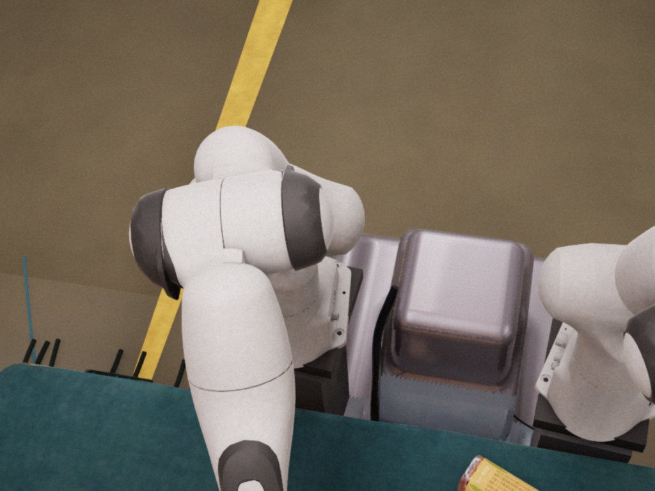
Question: In three-dimensional space, how far apart are pixel (54, 419) and pixel (460, 367)? Roughly is fine.
Answer: 0.7 m

Question: How far off is pixel (619, 398) from whoever took this picture? Roughly is fine.
Answer: 1.5 m

Question: Measure the straight-line distance from pixel (282, 195) to pixel (619, 398). Roughly is fine.
Answer: 0.7 m

